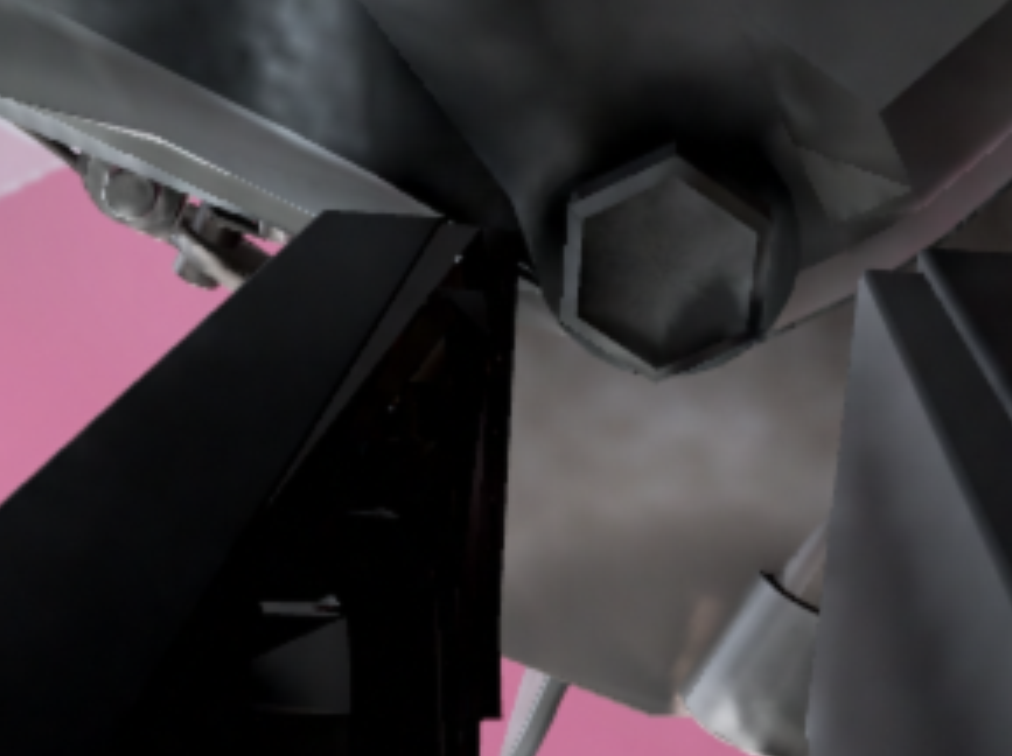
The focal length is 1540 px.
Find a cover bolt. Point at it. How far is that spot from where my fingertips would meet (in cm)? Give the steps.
Where the fingertips would meet: pixel (664, 498), depth ≈ 8.3 cm
Cover bolt: pixel (611, 281), depth ≈ 8.5 cm
Ahead = object depth − fingertip depth = 8.5 − 8.3 = 0.2 cm
Right of the fingertips ≈ -0.3 cm
Down from the fingertips ≈ -1.2 cm
Straight-line distance = √(ahead² + right² + down²) = √(0.2² + (-0.3)² + (-1.2)²) = 1.3 cm
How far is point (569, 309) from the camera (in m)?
0.085
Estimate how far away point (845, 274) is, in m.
0.093
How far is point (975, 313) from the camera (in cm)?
6.7
